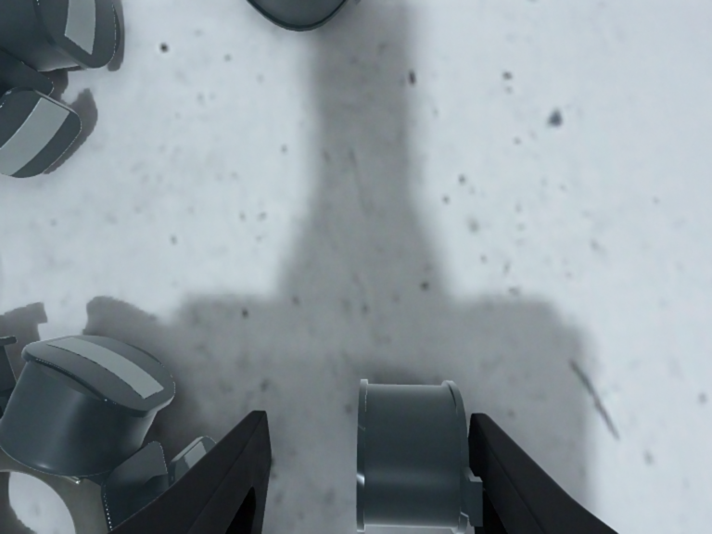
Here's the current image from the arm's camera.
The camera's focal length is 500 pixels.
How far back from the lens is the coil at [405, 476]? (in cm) 8.9
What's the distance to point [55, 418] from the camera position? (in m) 0.092
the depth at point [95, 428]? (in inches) 3.7
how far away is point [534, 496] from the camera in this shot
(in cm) 7.0
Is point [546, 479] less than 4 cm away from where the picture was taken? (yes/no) No.
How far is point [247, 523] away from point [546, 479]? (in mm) 54
